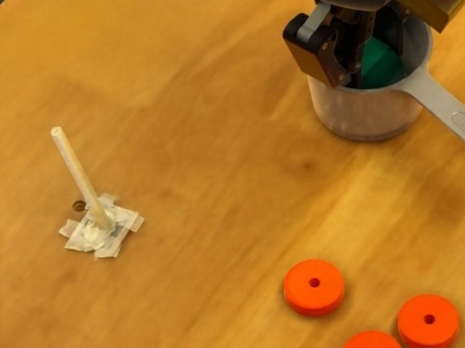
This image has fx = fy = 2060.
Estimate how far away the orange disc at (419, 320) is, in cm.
127.0
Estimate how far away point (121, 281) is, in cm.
130.2
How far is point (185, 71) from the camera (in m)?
1.41
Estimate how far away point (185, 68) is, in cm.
141.3
